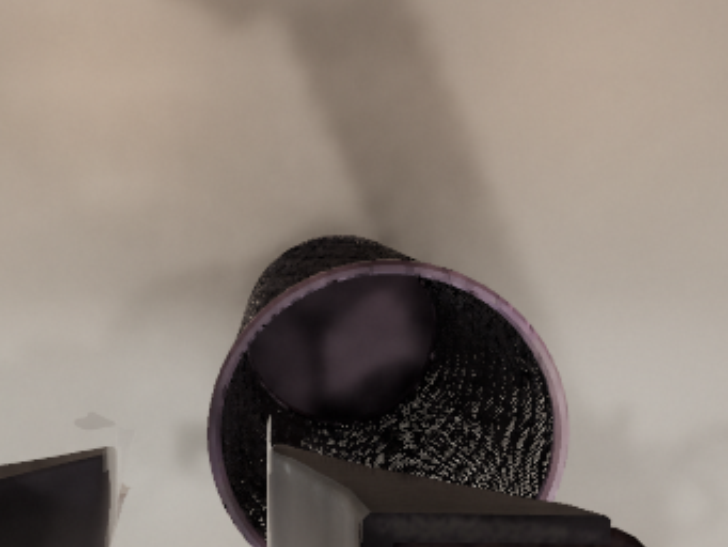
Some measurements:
What depth would a depth sensor at the camera report for the mesh pen pot at (295, 364), in inches? Tell me briefly. It's 9.7 inches away.
Depth reading at point (592, 103), in inches? Tell me briefly. I'd estimate 9.8 inches.
Check which of point (532, 387) and point (95, 118) is farther from the camera. Tell me briefly. It's point (95, 118).
How far apart are point (592, 103) and point (118, 39) in real space, point to point, in inches? Tell me briefly. Close to 7.5 inches.
Tell me the distance from the camera to point (583, 124). Use inches. Tell me briefly. Roughly 9.8 inches from the viewpoint.
How much is the distance from point (95, 118) to the mesh pen pot at (295, 364), in inches? Tell me briefly. About 5.2 inches, straight-line.
Depth reading at point (188, 353), in inches? Tell me briefly. Approximately 9.4 inches.
How far is point (165, 289) away from point (188, 353), in inches? Tell me briefly. I get 1.2 inches.
